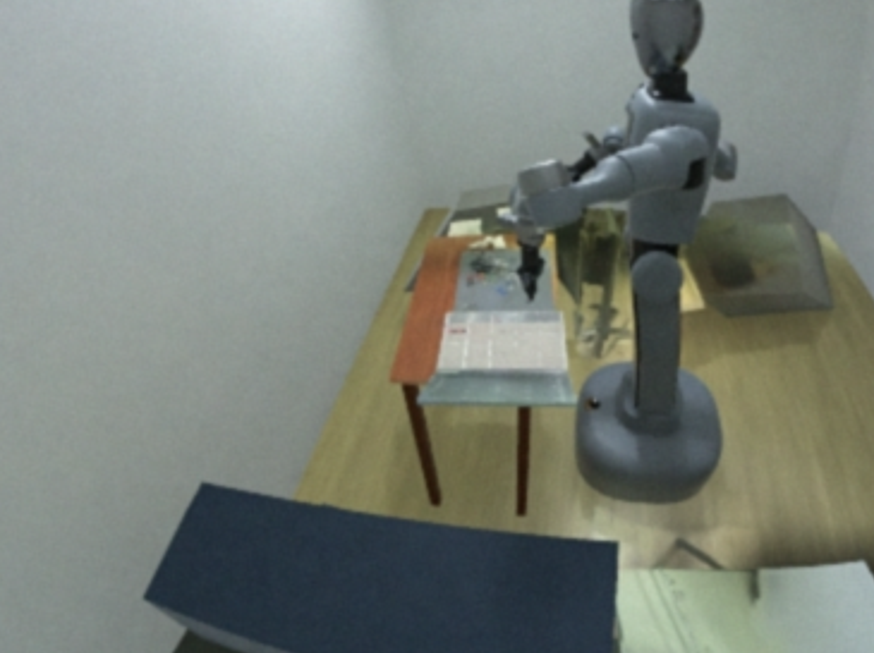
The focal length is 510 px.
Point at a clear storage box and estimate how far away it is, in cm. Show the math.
Pixel: (527, 371)
Opposite edges: (438, 358), (567, 358)
Apparent span = 567 - 438 = 129 px
Real span ~ 32.9 cm
Depth = focal length * real span / apparent span = 510 * 32.9 / 129 = 130.1 cm
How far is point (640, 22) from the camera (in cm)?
80.5
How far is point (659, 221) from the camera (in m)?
1.089
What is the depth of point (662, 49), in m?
0.820
